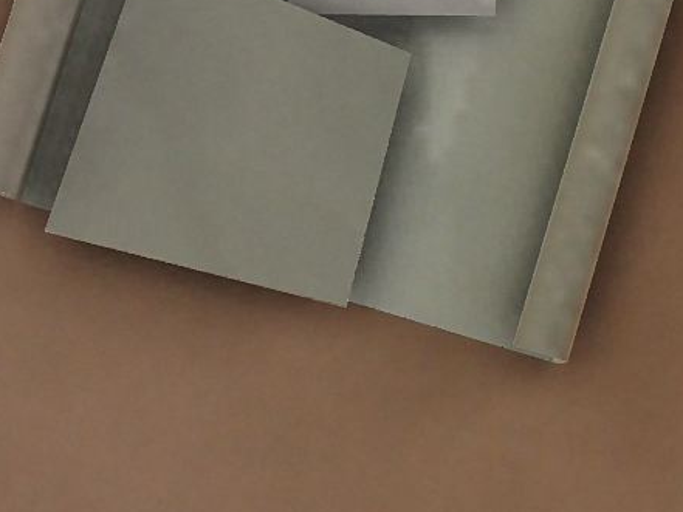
In camera coordinates, the flat square scrap at pixel (188, 152) has a depth of 15.8 cm.
In this image, the depth of point (375, 96) is roughly 15.9 cm.
The camera is separated from point (212, 453) by 16.8 cm.
From the lens, point (231, 31) is about 16.0 cm away.
Point (575, 249) appears at a camera distance of 14.6 cm.
From the viewpoint of this photo, point (56, 305) is 17.0 cm away.
Point (446, 39) has a depth from the camera of 16.8 cm.
